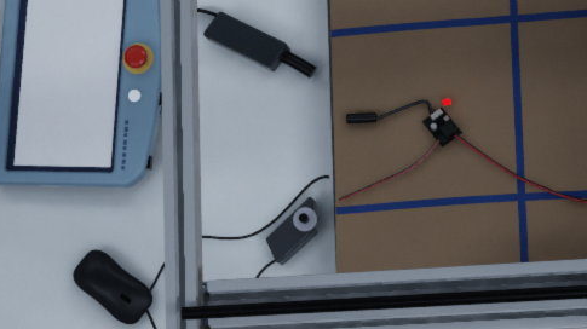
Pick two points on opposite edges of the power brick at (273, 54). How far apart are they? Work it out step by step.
True size ~ 15.6 cm
Edge pixels: (210, 24), (313, 74)
Size in pixels = sqrt((313 - 210)**2 + (74 - 24)**2) = 114 px
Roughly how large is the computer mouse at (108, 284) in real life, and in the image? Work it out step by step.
True size ~ 11.1 cm
Edge pixels: (80, 261), (144, 313)
Size in pixels = sqrt((144 - 80)**2 + (313 - 261)**2) = 82 px
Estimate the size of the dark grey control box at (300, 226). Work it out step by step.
True size ~ 8.2 cm
Edge pixels: (272, 254), (317, 211)
Size in pixels = sqrt((317 - 272)**2 + (254 - 211)**2) = 62 px
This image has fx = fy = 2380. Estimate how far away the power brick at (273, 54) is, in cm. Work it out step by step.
Distance = focal length * true size / size in pixels = 2380 * 15.6 / 114 = 325.7 cm
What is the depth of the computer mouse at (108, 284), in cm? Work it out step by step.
Distance = focal length * true size / size in pixels = 2380 * 11.1 / 82 = 322.2 cm
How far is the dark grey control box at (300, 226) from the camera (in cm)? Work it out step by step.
Distance = focal length * true size / size in pixels = 2380 * 8.2 / 62 = 314.8 cm
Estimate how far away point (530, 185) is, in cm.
303.5
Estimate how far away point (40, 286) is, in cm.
323.8
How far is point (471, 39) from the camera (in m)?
3.094
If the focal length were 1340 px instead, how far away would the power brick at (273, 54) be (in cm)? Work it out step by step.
Distance = focal length * true size / size in pixels = 1340 * 15.6 / 114 = 183.4 cm
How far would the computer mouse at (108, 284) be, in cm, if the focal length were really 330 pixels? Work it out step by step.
Distance = focal length * true size / size in pixels = 330 * 11.1 / 82 = 44.7 cm
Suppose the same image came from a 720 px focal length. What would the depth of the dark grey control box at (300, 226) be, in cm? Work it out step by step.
Distance = focal length * true size / size in pixels = 720 * 8.2 / 62 = 95.2 cm
